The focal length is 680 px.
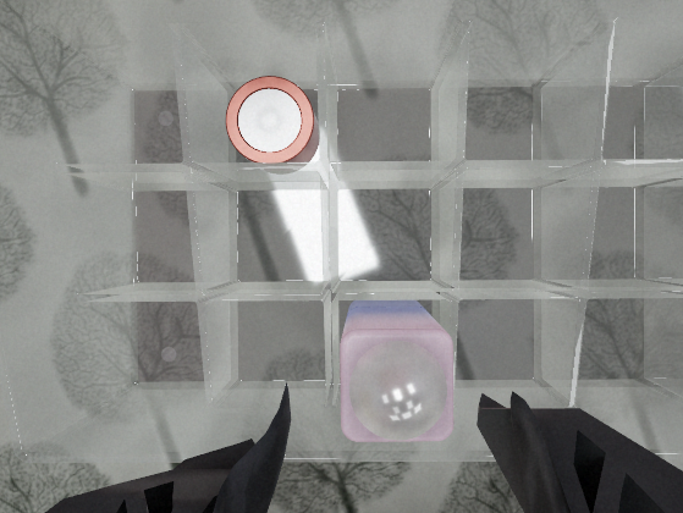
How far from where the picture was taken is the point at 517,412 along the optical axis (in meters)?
0.083

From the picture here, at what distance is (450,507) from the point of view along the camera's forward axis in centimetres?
19.7

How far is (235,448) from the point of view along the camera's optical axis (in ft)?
0.324

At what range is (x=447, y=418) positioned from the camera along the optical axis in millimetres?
122

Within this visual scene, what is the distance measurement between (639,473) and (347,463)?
0.130 meters

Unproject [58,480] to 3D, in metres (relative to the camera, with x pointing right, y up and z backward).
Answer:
(-0.083, -0.066, -0.200)

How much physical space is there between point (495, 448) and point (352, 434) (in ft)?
0.104

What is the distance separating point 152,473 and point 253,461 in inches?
5.15

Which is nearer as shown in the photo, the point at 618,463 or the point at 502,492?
the point at 618,463

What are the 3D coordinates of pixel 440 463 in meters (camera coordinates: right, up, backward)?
(0.029, -0.060, -0.196)

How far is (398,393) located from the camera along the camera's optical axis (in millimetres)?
110

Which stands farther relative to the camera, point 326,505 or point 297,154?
point 326,505

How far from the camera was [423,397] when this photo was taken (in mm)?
111

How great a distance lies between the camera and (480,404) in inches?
4.02

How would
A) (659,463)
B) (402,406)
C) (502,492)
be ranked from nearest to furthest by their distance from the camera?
(659,463) → (402,406) → (502,492)

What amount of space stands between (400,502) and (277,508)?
0.117 ft

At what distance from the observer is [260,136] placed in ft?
0.555

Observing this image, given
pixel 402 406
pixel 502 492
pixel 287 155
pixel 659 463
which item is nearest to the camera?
pixel 659 463

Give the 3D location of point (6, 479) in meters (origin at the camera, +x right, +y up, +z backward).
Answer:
(-0.098, -0.065, -0.200)

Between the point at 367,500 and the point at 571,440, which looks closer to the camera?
the point at 571,440

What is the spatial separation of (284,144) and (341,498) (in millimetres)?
104

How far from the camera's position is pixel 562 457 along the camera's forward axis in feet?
0.262
